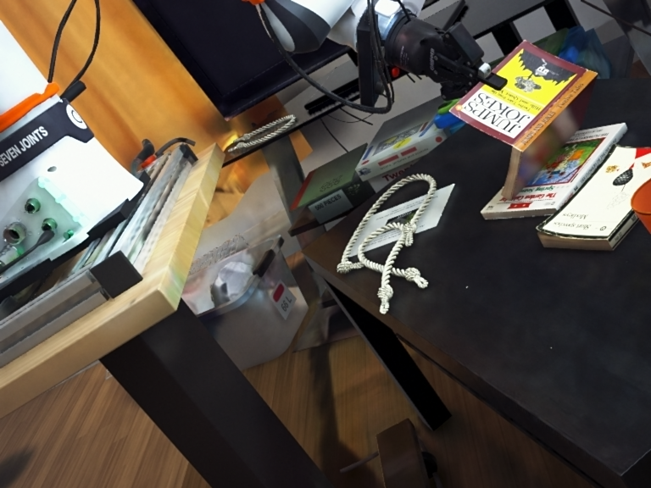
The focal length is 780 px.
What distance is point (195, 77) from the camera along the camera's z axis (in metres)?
2.154

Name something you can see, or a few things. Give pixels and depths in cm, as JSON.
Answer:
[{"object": "white rope", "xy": [414, 274], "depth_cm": 106.7}, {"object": "puzzle box", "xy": [338, 204], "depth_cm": 199.0}, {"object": "green box", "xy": [319, 185], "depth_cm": 208.1}, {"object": "book", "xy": [523, 105], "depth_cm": 104.8}]

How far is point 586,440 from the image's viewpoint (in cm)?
65.9

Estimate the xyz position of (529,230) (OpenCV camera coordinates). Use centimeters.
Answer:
(26.6, -1.8, 101.5)

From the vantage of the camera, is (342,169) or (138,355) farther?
(342,169)

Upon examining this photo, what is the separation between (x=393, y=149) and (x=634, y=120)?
82.7 centimetres

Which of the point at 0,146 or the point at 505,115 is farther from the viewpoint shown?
the point at 505,115

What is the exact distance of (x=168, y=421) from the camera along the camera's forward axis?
1.038 meters

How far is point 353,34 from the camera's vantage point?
1148 millimetres

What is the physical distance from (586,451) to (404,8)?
2.239 ft

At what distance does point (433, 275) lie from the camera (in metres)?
1.064

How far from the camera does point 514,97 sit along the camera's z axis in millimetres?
1060

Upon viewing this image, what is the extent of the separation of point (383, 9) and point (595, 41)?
0.782 metres

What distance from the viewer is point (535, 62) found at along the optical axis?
109.6 cm

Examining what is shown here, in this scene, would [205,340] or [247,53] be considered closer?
[205,340]

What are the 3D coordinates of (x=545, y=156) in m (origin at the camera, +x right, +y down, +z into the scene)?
(0.308, -0.123, 1.091)

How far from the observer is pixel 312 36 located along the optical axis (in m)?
1.076

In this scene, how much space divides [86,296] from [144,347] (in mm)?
213
